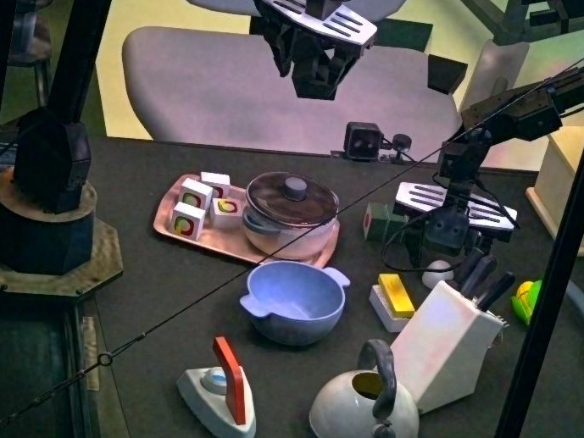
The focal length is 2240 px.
Query: How far does the white block at (227, 213) lie from the point of view of this shot, in m? Reply in plain English.
Result: Somewhere near 2.9 metres.
Query: Give the depth of the toy knife at (487, 297) relative to the camera. Report lengths in m. Reply in plain English.
Result: Roughly 2.6 metres.
Query: What distance separates the toy knife at (487, 297) from point (343, 181), in m? Reply in plain English.
Result: It comes to 0.5 metres.
Query: Where along the depth axis is the white kettle at (359, 424), counting from the camera, in m? Reply in plain English.
Result: 2.5 metres or so.
Query: What is the distance between the camera and point (114, 338), in m? Reply in plain English.
Result: Looks like 2.6 metres.
Query: Please estimate how far the white block at (227, 213) lies from the white kettle at (359, 424). Report lengths in m. Reply in plain English.
Result: Just about 0.5 metres.
Query: Distance of the dark pot lid at (284, 208) from the lens, in m? Reply in plain English.
Result: I'd estimate 2.8 metres.
